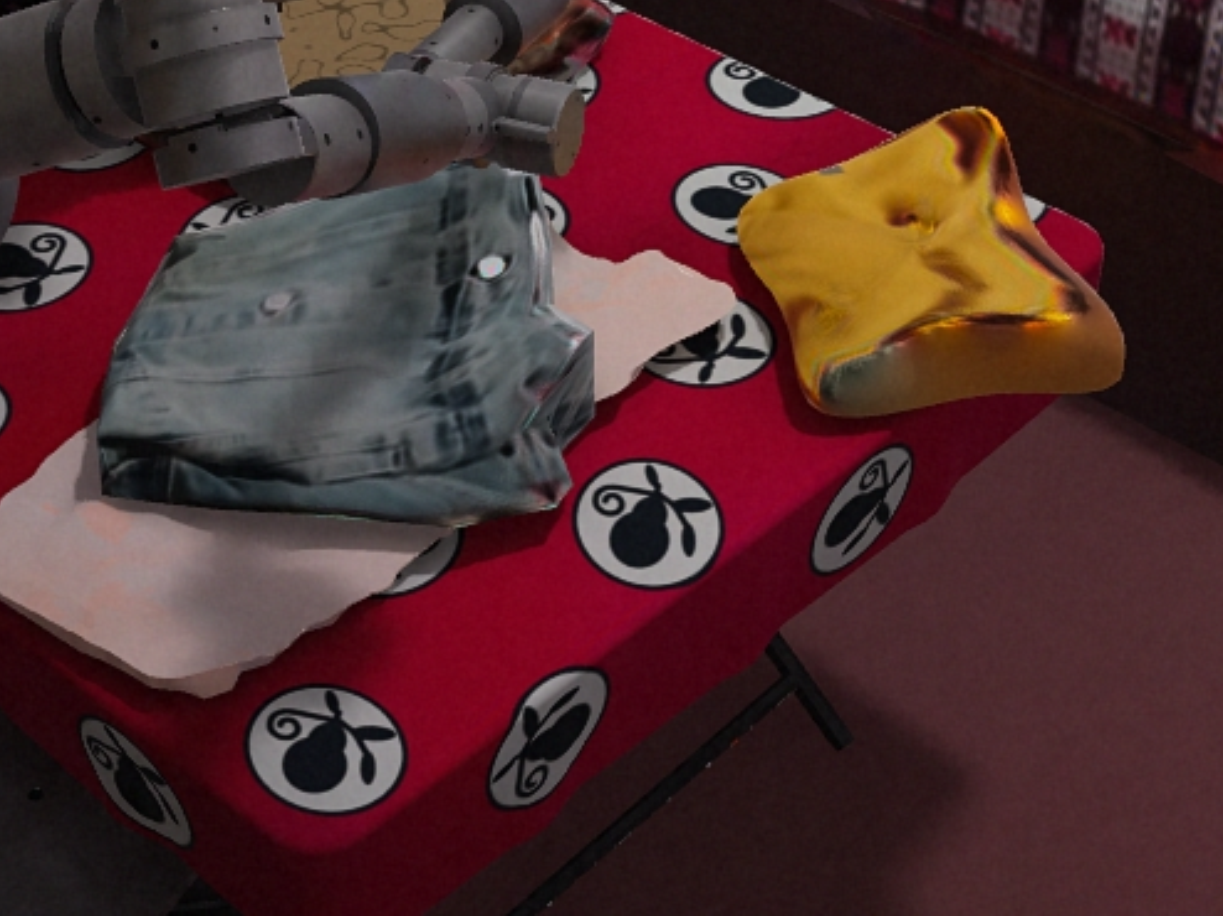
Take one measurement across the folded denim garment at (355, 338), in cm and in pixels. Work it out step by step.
Real size: about 35.8 cm
Edges: (124, 325), (593, 352)
Size in pixels = sqrt((593 - 124)^2 + (352 - 325)^2) = 470 px
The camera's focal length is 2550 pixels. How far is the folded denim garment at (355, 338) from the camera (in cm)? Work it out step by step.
Distance = focal length * real size / size in pixels = 2550 * 35.8 / 470 = 194.2 cm
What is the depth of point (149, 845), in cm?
189.9
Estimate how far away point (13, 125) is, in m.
1.292
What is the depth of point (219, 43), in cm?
123.6
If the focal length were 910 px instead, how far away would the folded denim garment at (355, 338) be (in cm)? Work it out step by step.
Distance = focal length * real size / size in pixels = 910 * 35.8 / 470 = 69.3 cm
